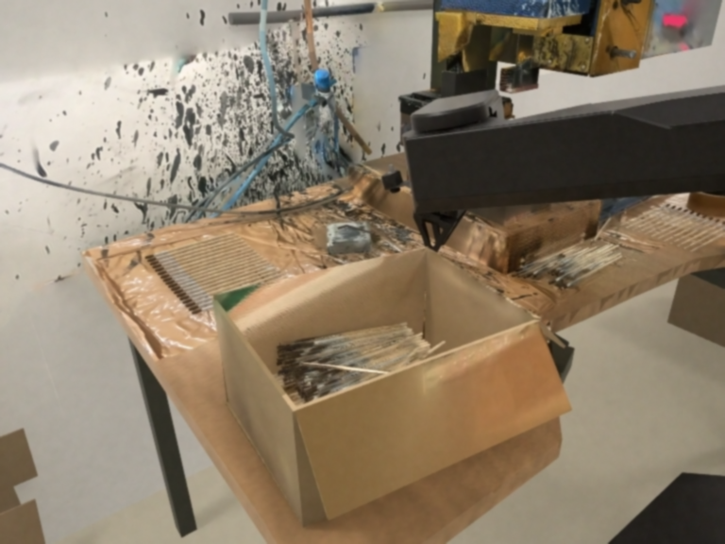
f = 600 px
pixel 282,432 camera depth = 561 mm.
camera-to-grey block at 340,244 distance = 1090 mm.
distance from camera to the brown cardboard box at 495,360 = 600 mm.
which nearer pixel 478,157 vs pixel 644,530 = Pixel 478,157.
depth at pixel 688,3 = 1055 mm.
the brown cardboard box at 495,360–the grey block at 340,244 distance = 538 mm.
pixel 385,382 camera depth = 551 mm.
